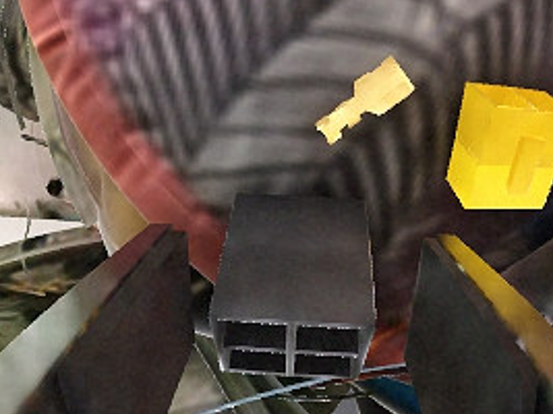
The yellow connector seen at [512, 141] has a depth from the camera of 69 millimetres.
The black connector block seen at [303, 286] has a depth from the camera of 73 millimetres.
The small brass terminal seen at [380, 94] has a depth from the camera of 77 millimetres.
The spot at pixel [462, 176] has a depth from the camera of 79 millimetres.
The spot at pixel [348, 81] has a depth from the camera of 76 millimetres.
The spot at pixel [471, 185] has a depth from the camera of 76 millimetres.
